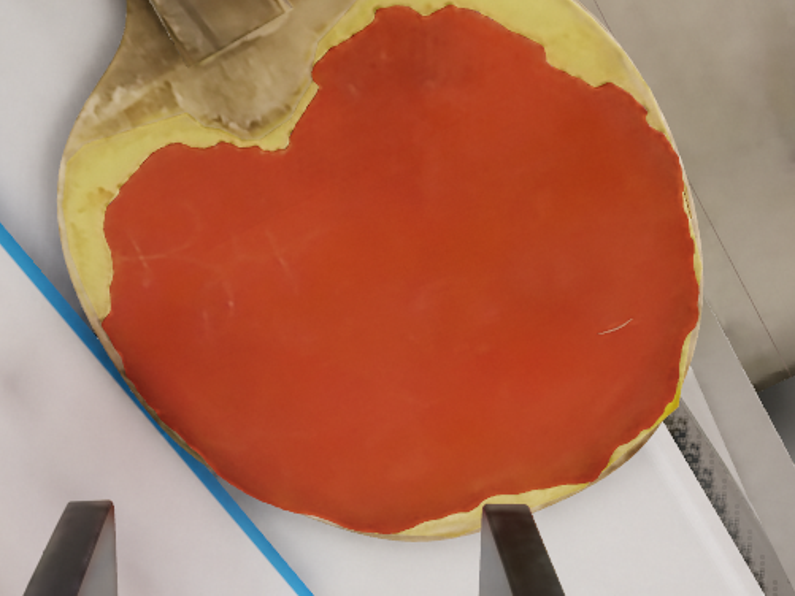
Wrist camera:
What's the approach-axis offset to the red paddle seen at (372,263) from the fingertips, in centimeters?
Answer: It's 9.6 cm.
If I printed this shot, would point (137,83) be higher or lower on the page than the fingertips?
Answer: Point (137,83) is higher in the shot.
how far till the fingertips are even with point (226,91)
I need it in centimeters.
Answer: Something like 9.2 cm.
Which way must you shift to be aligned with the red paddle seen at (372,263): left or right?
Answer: Right, that's it.
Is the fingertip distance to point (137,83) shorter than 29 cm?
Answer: yep
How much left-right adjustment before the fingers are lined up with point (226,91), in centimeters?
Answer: Something like 1.8 cm left.
